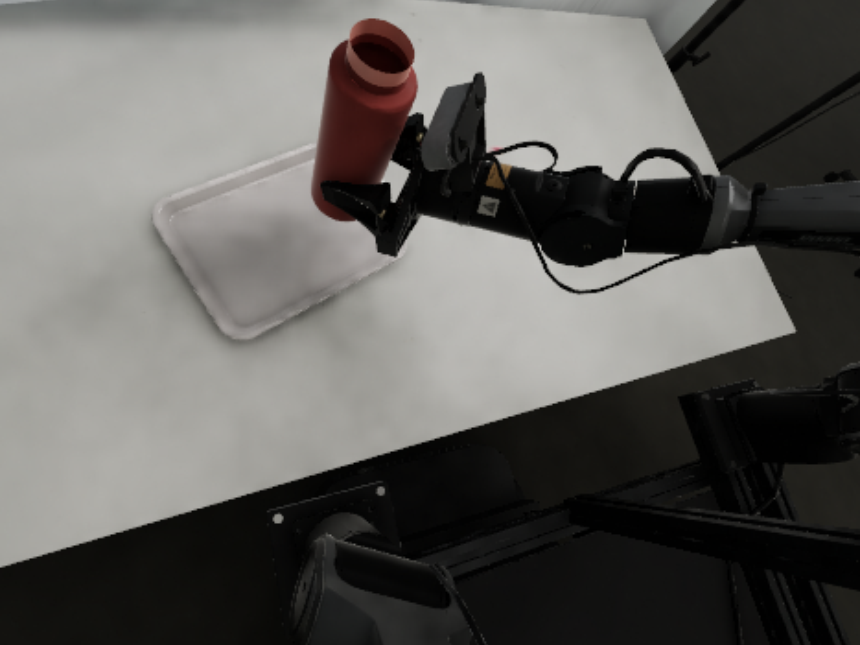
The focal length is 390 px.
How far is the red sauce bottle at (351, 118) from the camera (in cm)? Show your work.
Physical size ~ 6.7 cm
Endpoints: (321, 114), (403, 126)
Size in pixels = sqrt((403 - 321)**2 + (126 - 114)**2) = 83 px
Depth = focal length * physical size / size in pixels = 390 * 6.7 / 83 = 31.5 cm
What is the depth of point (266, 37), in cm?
54.8
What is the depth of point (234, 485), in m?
0.397
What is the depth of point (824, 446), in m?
0.460
